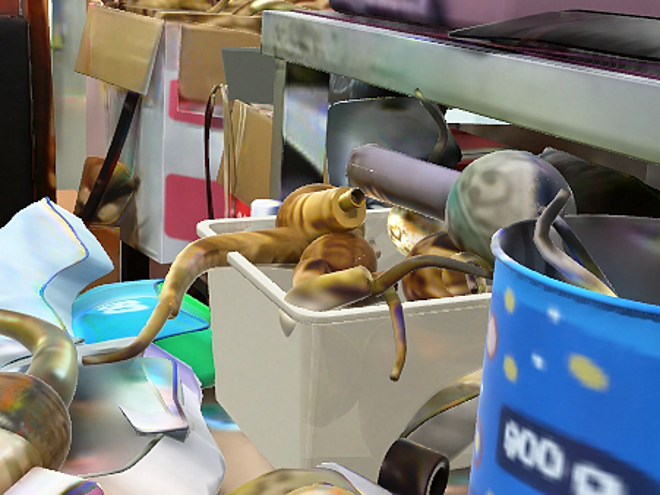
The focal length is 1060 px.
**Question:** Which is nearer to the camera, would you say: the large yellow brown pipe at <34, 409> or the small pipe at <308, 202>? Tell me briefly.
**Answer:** I'd say the large yellow brown pipe.

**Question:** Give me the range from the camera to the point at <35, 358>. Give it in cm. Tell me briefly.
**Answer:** Close to 53.1 cm.

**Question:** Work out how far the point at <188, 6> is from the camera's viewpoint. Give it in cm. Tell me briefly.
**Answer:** About 170.6 cm from the camera.

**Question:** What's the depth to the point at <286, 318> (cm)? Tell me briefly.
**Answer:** I'd say 53.9 cm.

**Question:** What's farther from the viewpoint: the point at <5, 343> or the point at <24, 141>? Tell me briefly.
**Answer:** Looks like the point at <24, 141>.

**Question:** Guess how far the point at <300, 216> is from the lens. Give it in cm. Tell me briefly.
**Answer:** It's roughly 63.4 cm from the lens.

